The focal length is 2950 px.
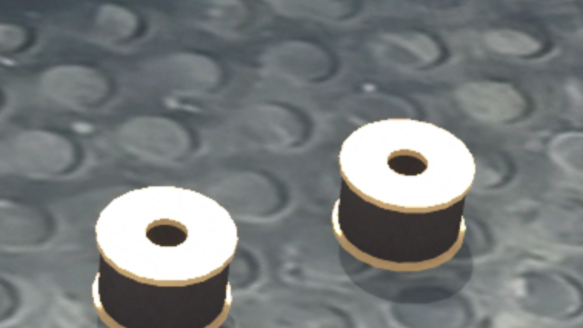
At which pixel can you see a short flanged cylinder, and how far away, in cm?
(146,273), 53.3 cm

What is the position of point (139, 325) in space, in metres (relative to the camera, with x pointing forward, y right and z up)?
(0.541, -0.028, -0.030)

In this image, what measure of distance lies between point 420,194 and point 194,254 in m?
0.047

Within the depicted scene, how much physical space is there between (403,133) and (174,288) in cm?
6.2

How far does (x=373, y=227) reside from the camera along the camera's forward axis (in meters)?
0.560

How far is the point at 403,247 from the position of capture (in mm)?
561

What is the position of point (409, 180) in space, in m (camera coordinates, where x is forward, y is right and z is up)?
(0.559, 0.022, -0.003)

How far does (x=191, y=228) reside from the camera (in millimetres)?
543

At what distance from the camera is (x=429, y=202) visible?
555mm

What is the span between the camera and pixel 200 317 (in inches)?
21.36

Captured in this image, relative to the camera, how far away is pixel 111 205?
546 mm

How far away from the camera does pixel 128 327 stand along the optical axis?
1.781 ft

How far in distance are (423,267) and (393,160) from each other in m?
0.021

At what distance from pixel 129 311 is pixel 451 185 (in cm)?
6.7

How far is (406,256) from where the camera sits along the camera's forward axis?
1.846 ft
